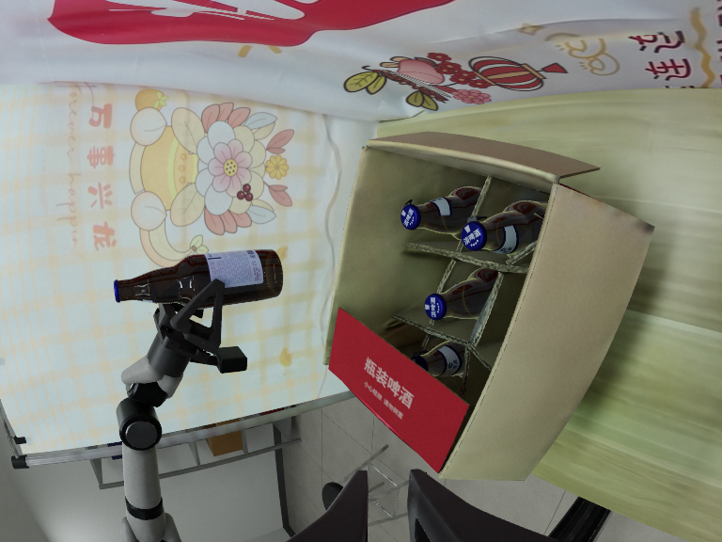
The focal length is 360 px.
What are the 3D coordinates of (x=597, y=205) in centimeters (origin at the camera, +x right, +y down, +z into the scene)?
(16.2, -4.5, 21.0)

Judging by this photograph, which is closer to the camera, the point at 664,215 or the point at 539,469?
the point at 664,215

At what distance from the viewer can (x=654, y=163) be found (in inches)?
13.17

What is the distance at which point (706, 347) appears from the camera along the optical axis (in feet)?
0.95

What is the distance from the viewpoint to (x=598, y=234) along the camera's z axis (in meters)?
0.22

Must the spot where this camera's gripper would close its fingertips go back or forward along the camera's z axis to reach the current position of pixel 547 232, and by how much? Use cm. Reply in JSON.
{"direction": "forward", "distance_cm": 12.9}

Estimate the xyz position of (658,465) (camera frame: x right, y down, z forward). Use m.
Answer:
(0.408, 0.266, 0.327)

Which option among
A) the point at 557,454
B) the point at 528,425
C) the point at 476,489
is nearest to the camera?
the point at 528,425

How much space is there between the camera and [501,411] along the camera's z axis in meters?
0.27

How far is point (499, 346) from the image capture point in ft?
1.32

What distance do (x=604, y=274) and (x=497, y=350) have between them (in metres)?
0.19

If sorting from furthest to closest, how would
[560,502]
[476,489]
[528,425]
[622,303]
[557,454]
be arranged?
[476,489] → [560,502] → [557,454] → [528,425] → [622,303]

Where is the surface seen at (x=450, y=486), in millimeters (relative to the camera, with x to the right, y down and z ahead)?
(460, 1104, 1591)

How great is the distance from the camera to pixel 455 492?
1566 millimetres

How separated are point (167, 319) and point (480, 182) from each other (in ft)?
1.54

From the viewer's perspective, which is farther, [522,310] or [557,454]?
[557,454]

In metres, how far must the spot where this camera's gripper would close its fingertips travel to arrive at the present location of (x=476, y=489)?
1.78

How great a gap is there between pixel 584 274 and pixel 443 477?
22.5 cm

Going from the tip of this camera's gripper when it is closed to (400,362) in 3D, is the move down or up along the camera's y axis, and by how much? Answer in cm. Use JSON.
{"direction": "down", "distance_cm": 3.1}

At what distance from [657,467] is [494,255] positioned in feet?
1.28

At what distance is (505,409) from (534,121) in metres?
0.42

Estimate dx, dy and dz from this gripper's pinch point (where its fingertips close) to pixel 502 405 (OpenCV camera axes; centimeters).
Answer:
(10.8, 4.9, 17.8)

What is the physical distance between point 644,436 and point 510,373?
322 mm

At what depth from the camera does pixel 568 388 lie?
0.847 feet

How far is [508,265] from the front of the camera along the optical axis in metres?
0.34

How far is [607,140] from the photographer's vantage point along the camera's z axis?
1.254 feet

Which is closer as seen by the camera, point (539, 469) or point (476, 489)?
point (539, 469)
